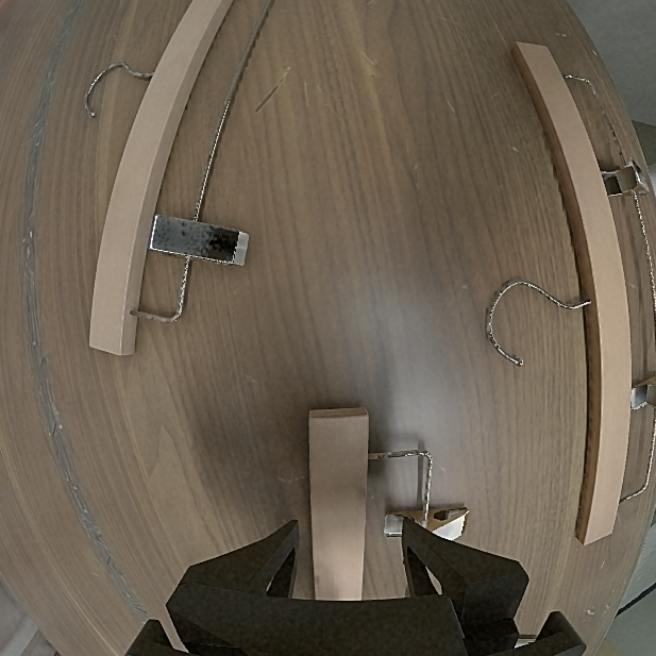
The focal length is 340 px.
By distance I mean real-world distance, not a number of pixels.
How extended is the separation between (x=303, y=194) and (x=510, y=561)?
0.179 m

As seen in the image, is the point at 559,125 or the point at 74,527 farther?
the point at 74,527

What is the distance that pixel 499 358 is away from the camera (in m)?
0.168

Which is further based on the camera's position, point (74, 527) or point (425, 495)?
point (74, 527)

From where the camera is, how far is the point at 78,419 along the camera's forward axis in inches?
7.08

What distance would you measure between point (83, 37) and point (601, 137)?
0.434 metres

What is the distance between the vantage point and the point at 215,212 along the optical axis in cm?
16.9

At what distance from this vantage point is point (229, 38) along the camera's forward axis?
0.529 feet

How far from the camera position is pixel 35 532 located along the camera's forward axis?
19.2 cm

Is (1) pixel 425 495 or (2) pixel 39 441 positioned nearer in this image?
(1) pixel 425 495

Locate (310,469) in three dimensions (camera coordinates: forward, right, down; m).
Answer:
(0.151, -0.008, 0.067)

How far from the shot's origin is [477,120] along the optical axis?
16.0 cm

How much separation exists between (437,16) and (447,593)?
0.309m

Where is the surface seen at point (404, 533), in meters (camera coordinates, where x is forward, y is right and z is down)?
(0.132, 0.033, 0.094)

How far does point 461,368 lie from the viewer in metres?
0.169

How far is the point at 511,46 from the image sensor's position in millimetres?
154

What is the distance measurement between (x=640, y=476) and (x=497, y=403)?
0.567 ft
